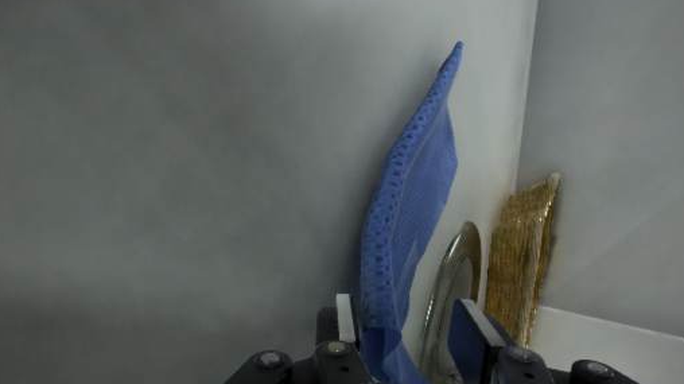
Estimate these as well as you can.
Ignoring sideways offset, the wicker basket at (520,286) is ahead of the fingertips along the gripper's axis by 35 cm.
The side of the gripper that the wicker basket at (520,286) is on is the right.
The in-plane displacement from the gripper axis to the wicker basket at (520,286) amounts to 21 cm to the right and 14 cm down.
